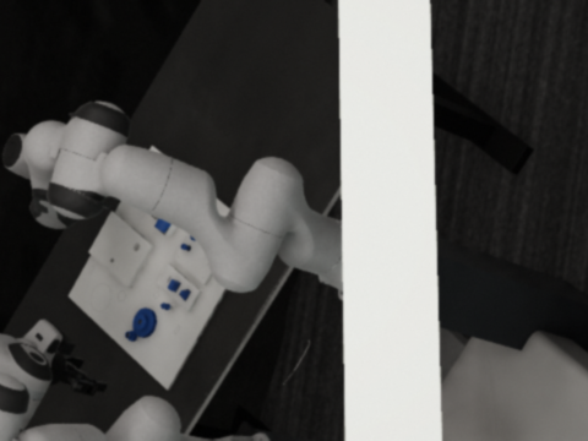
Depth reading at the large blue disc located at (x=146, y=314) in meters? Answer: about 4.43 m
What's the camera's distance to pixel (x=250, y=173) in meters? Answer: about 3.82 m
Let me know the depth of pixel (x=450, y=410). In meters, please. Answer: about 4.55 m
Checking: how far is pixel (x=205, y=116) from my camera right now in meters? Answer: about 4.46 m
Say which is more distant from the camera: pixel (x=290, y=200) or pixel (x=30, y=426). Answer: pixel (x=30, y=426)
